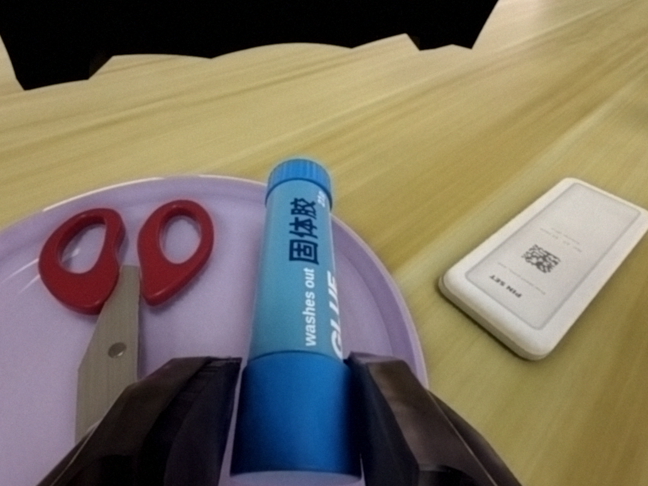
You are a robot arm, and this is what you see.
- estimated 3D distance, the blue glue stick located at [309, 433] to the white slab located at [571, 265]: 15.4 cm
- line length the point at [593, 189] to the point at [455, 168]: 7.6 cm
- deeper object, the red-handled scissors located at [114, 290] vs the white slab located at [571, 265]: the white slab
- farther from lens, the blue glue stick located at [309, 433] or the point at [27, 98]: the point at [27, 98]
